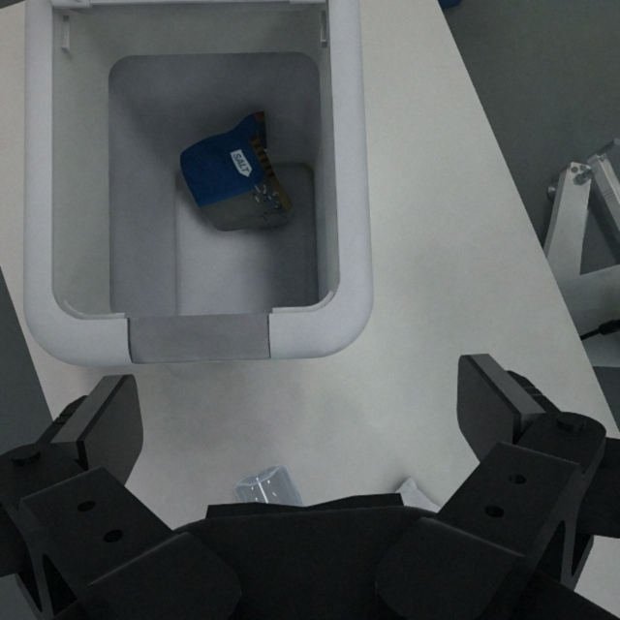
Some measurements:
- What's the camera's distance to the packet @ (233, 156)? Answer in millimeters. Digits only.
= 528
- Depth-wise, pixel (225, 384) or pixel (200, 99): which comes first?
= pixel (200, 99)
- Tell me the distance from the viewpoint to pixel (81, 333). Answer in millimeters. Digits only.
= 293
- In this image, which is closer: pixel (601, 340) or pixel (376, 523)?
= pixel (376, 523)
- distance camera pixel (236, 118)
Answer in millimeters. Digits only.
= 537
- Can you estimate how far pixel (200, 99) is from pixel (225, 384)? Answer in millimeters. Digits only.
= 300
